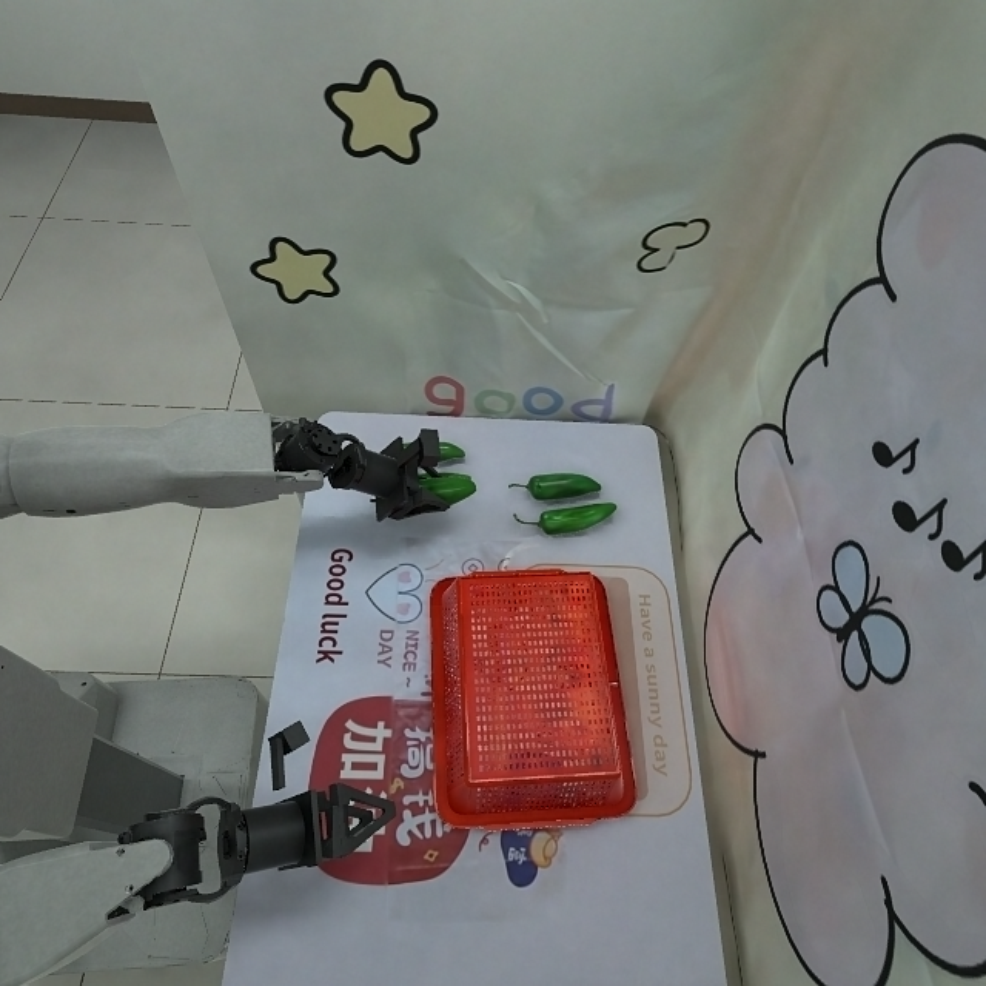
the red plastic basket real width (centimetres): 26.8
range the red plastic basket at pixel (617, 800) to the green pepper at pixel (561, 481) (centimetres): 46.9
